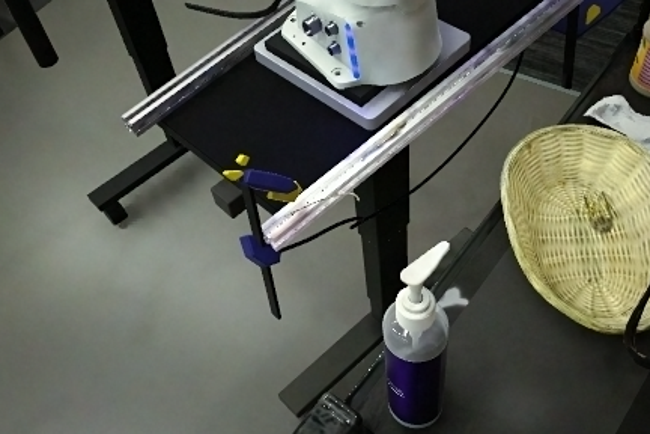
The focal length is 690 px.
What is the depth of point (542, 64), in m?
2.021
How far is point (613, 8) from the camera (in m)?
1.012
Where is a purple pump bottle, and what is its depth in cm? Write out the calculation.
Location: (414, 375)
Opposite edges: (385, 364), (446, 364)
Apparent span = 446 - 385 = 61 px
Physical span ~ 4.5 cm
Depth = focal length * physical span / apparent span = 690 * 4.5 / 61 = 50.9 cm
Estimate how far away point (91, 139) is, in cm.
208.7
